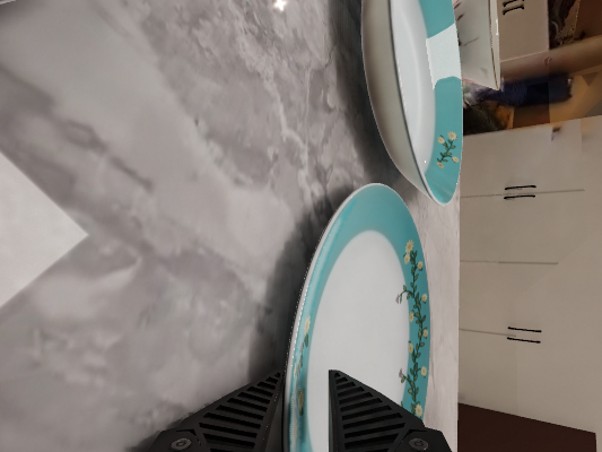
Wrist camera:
Question: I'd like to know which is nearer the camera: the spot at pixel <371, 235> or the turquoise floral deep plate located at <426, 52>. Tell me briefly.
Answer: The spot at pixel <371, 235> is in front.

Question: I'd like to know which is nearer the camera: the spot at pixel <421, 123> or the spot at pixel <392, 22>. Tell me briefly.
Answer: The spot at pixel <392, 22> is in front.

Question: I'd like to know which is nearer the camera: the spot at pixel <140, 156> or the spot at pixel <473, 80>. Tell me briefly.
Answer: The spot at pixel <140, 156> is in front.

Question: I'd like to know which is nearer the camera: the spot at pixel <424, 20> or the spot at pixel <456, 261>. Tell me briefly.
Answer: The spot at pixel <424, 20> is in front.

Question: What's the spatial distance between the turquoise floral deep plate located at <426, 52> and the spot at pixel <473, 80>? (Unit: centimetres) Tell me briefly.
Answer: I get 8.3 cm.

